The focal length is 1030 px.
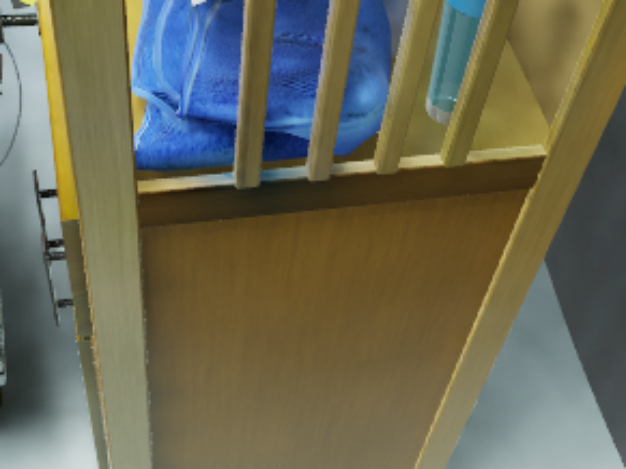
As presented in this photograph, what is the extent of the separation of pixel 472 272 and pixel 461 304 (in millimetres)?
49

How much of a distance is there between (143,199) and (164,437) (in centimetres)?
35.7

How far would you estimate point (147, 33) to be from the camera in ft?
2.491

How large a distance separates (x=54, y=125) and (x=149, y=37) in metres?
0.093

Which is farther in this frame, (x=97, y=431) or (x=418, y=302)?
(x=97, y=431)

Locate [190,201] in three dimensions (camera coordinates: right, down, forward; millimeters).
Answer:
(-83, -22, 710)

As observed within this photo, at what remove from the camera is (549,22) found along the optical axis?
782mm

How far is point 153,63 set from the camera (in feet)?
2.380

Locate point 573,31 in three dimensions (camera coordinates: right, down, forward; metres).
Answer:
(0.188, -0.146, 0.747)

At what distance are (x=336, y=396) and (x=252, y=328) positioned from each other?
170 mm

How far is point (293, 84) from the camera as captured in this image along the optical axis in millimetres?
691

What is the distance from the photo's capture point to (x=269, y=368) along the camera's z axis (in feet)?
3.021

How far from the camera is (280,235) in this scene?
768 mm

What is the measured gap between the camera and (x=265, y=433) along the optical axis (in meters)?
1.021

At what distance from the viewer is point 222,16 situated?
733 millimetres

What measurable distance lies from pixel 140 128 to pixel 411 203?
8.06 inches

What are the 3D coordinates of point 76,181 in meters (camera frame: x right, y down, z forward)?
(-0.150, -0.033, 0.666)

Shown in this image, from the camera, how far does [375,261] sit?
32.38 inches

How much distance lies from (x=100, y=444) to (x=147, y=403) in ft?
0.305

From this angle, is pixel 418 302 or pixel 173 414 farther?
pixel 173 414
